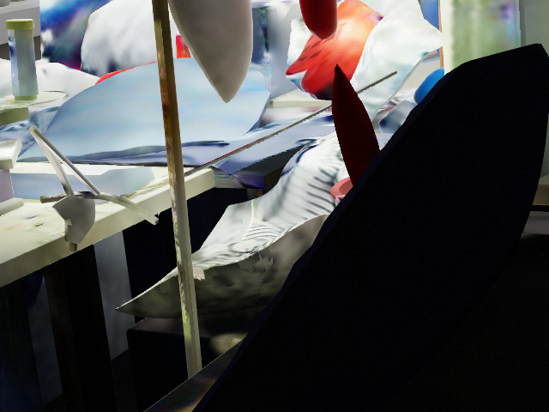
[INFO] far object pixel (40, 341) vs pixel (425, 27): pixel (40, 341)
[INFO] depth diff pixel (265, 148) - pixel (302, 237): 0.5 m
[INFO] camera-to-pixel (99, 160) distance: 2.7 m
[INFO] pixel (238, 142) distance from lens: 2.5 m
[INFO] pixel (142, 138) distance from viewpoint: 2.6 m
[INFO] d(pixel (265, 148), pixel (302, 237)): 0.5 m
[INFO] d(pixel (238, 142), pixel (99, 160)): 0.3 m
